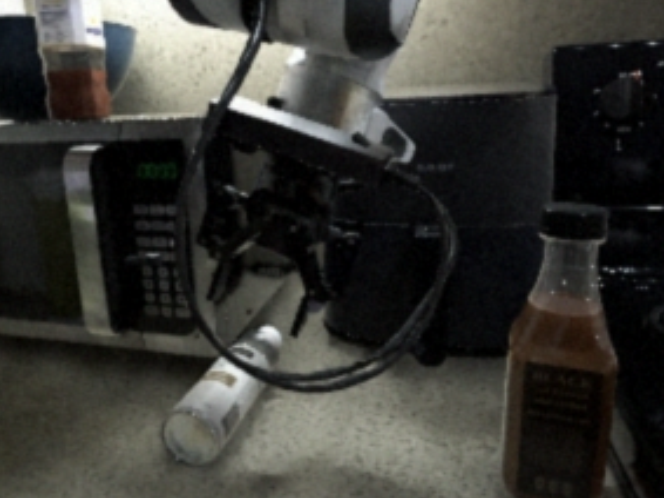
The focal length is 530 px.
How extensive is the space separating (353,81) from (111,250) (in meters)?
0.316

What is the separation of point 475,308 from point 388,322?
9.4 cm

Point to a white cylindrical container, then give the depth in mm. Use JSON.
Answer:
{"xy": [188, 421], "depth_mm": 428}

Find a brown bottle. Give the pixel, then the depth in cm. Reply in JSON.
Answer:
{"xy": [564, 438], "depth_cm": 37.8}

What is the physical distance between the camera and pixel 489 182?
21.90 inches

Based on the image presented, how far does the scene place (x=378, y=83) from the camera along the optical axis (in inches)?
16.91

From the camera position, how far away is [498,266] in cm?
57.5

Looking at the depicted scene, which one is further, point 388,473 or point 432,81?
point 432,81

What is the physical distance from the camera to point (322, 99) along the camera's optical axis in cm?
40.9

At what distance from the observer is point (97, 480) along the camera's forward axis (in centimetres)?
41.5

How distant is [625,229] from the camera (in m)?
0.699

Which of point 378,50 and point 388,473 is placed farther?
point 388,473

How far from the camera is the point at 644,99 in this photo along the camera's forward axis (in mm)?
642

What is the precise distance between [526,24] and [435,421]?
1.869ft

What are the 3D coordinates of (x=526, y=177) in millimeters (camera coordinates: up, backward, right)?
(75, -561, 194)

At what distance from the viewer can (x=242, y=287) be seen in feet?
2.056

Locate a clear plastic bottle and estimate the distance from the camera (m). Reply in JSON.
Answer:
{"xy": [80, 55], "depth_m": 0.535}

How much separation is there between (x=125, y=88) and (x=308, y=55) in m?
0.618

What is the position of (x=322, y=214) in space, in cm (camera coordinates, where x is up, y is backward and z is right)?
(3.0, -45.0, -1.1)

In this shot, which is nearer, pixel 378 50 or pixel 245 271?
pixel 378 50
